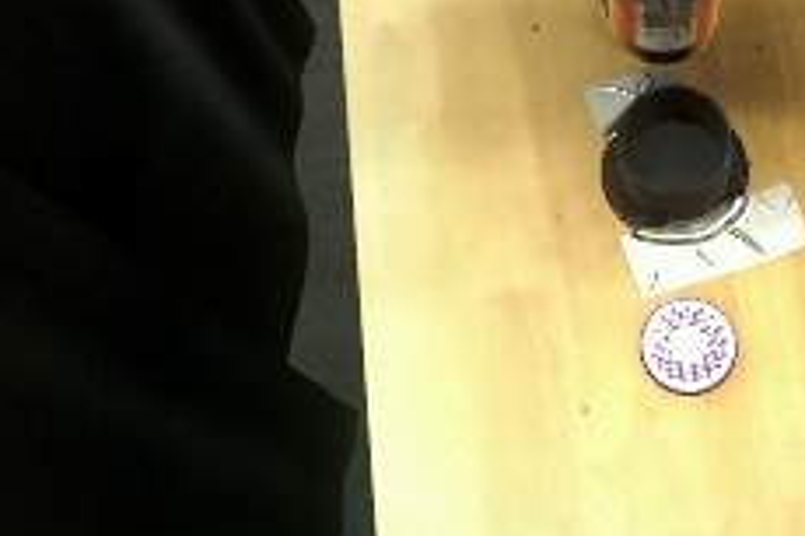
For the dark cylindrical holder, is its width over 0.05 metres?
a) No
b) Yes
b
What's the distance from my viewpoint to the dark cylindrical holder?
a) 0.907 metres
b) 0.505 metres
a
